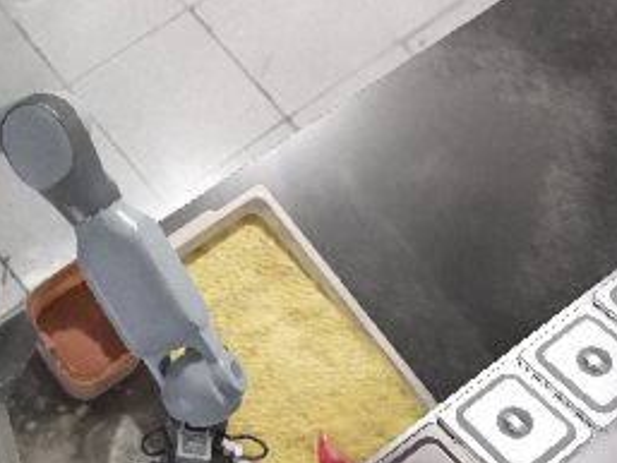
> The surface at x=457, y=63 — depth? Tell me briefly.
2.22 meters from the camera.
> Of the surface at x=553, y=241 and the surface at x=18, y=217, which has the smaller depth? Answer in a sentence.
Pretty sure it's the surface at x=553, y=241.
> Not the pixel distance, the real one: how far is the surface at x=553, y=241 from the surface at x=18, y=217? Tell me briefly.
~1.44 meters
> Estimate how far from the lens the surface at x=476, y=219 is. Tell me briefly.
About 2.11 meters from the camera.
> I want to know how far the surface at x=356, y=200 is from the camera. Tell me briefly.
About 2.07 meters from the camera.
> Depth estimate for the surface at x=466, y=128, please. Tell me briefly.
About 2.17 meters from the camera.
